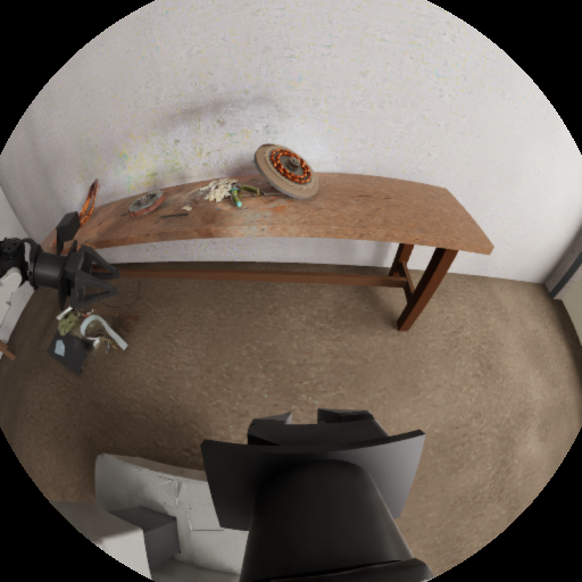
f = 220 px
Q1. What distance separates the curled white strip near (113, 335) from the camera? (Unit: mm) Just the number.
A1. 885

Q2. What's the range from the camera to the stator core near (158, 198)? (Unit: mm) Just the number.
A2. 632

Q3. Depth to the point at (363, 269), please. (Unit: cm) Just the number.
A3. 109.6

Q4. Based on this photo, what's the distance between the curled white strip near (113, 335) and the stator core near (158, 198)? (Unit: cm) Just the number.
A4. 77.7

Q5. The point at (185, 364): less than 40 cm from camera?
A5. nope

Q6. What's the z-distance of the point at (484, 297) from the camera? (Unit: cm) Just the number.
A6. 92.8

